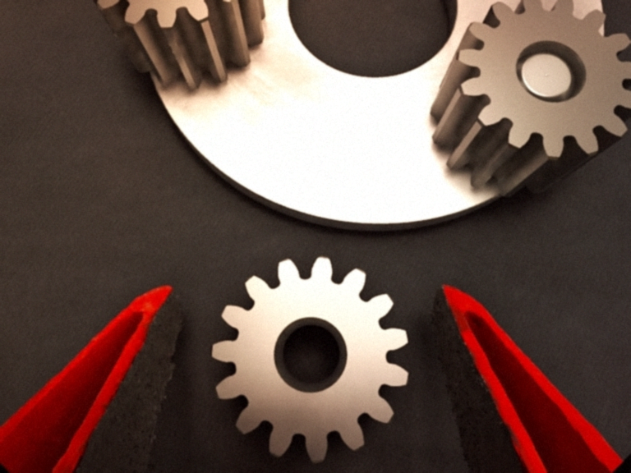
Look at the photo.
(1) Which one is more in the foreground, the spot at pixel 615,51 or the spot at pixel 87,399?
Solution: The spot at pixel 87,399.
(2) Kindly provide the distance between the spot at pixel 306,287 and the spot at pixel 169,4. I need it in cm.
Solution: 7.3 cm.
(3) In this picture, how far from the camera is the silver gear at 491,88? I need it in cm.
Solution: 10.4 cm.
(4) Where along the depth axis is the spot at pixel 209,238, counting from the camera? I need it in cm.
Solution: 13.1 cm.
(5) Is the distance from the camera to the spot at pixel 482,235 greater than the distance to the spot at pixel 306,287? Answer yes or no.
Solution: Yes.
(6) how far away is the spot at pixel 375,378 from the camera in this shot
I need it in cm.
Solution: 9.8 cm.
